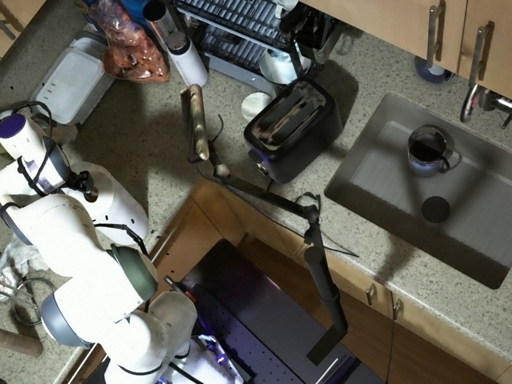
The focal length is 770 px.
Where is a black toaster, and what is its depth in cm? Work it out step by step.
Position in the image: (277, 134)
Opposite edges: (257, 163), (330, 95)
Span in the image = sqrt((330 - 257)^2 + (163 - 95)^2) = 100 px
Physical span ≈ 26.3 cm
Distance = focal length * physical span / span in the image = 770 * 26.3 / 100 = 202.5 cm
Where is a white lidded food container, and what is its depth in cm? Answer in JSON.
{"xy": [77, 84], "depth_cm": 236.9}
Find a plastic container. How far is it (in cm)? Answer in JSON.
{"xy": [96, 91], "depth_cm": 235.3}
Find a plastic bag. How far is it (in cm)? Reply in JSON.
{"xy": [127, 36], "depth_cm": 227.6}
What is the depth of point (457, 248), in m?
2.236
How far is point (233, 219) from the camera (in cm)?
272.4
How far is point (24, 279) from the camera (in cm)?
220.0
